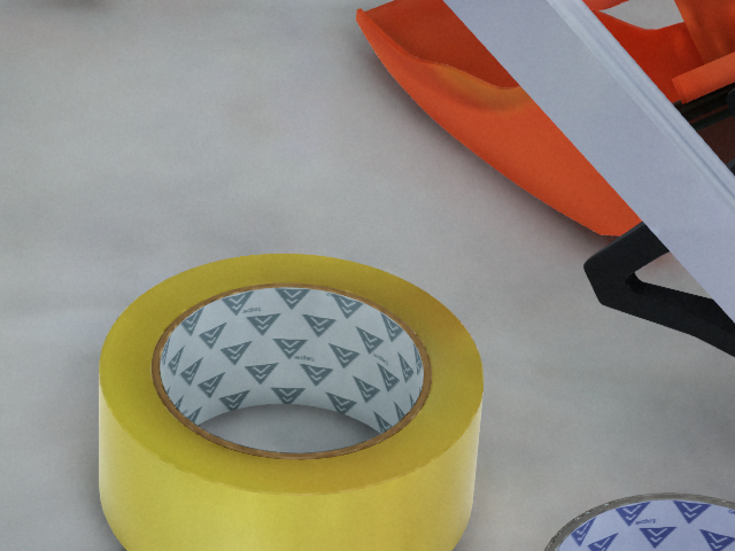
Depth estimate for the yellow tape roll at pixel <307, 348>, please. In millimeters, please. Tell me briefly.
Approximately 906 mm.
Estimate depth: the point at <472, 56>. In millimeters, please. Tell me briefly.
Close to 1068 mm.
In this picture, how far from the camera is the point at <341, 114> in millimeters? Tell me briefly.
It's about 1049 mm away.
Range to the point at <84, 60> in millimeters? Tell me briefly.
I'd estimate 1068 mm.
I'd like to know which is nearer the camera: the point at <168, 61> or the point at <168, 400>. Tell me briefly.
Looks like the point at <168, 400>.
